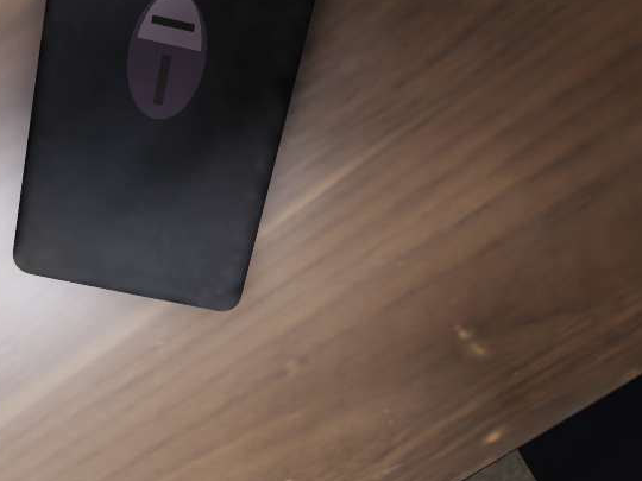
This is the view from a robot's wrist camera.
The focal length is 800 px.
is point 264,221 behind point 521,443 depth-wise no
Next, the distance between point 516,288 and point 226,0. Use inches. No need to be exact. 5
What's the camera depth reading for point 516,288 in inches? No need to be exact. 10
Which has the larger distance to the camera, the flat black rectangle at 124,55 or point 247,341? point 247,341
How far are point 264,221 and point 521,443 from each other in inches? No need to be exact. 4
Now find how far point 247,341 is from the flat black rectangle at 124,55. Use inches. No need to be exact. 4
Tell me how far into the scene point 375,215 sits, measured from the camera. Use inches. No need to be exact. 9
